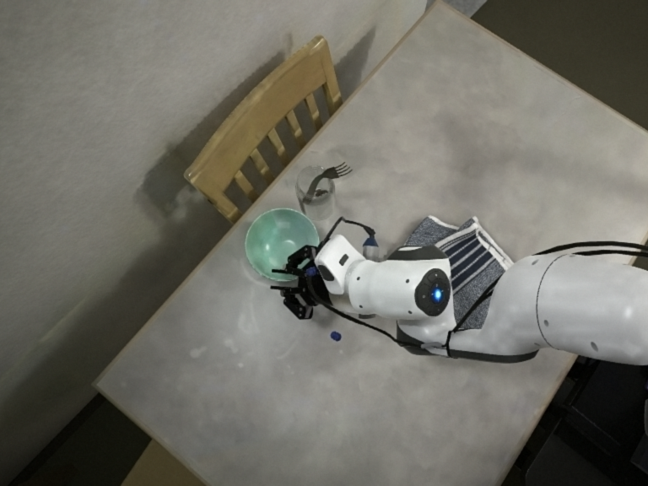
From this vantage point, how far off is the chair at x=264, y=105? Measure in mm. Write numbers in words.
Eight hundred sixty-one millimetres
What is the distance between the camera and the point at x=427, y=74? Measure in mm. Write numbers in words.
Nine hundred eighty-seven millimetres
The point at x=504, y=258 is how far from the camera? Measure in mm. Write numbers in words.
Eight hundred forty-four millimetres
Checking: how far is the point at x=41, y=142 from my camera right now? Measure in mm. Write numbers in words.
Six hundred forty-eight millimetres
Can you tell how far the point at x=392, y=406 is from the camera? Measure in mm. Write numbers in words.
Eight hundred four millimetres
